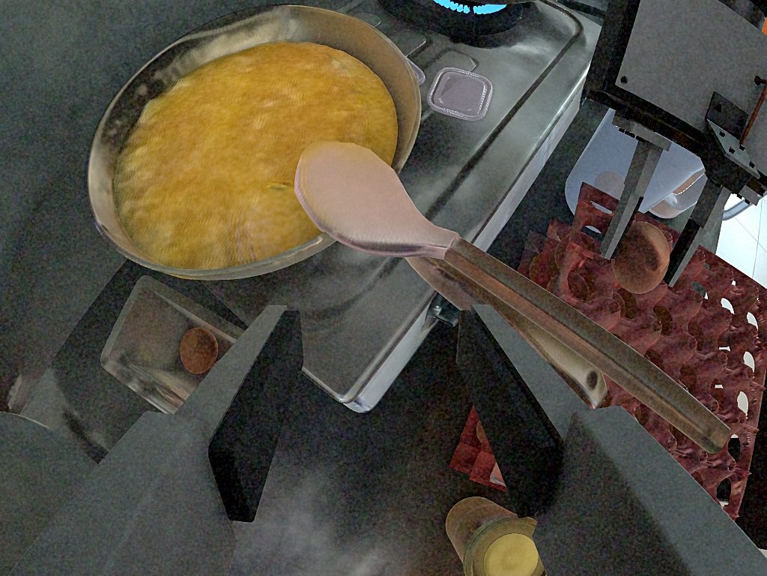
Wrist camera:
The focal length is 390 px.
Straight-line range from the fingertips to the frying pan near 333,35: thirty-seven centimetres.
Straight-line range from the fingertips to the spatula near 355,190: seventeen centimetres.
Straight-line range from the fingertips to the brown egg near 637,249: twenty centimetres.
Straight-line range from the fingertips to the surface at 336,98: twenty-nine centimetres.
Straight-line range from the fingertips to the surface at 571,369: sixteen centimetres.
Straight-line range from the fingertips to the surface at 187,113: thirty-four centimetres.
